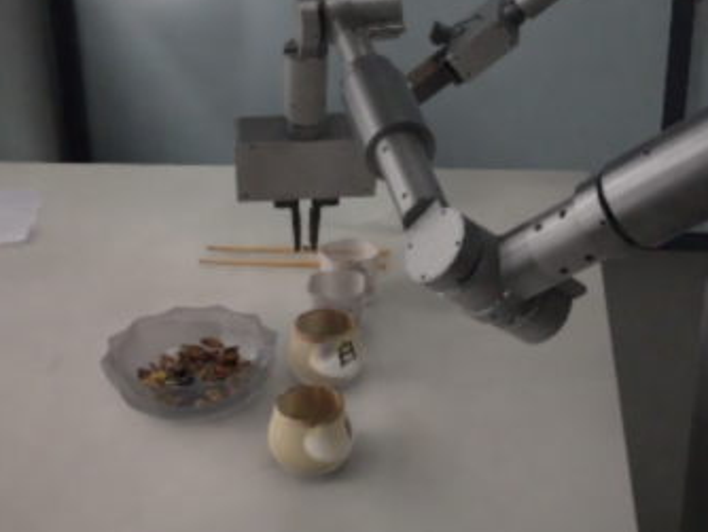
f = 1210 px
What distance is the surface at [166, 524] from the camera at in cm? 108
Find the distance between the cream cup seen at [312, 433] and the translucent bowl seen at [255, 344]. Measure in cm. 20
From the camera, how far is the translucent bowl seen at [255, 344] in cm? 129
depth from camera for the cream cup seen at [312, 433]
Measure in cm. 111
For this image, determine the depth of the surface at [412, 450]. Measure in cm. 117
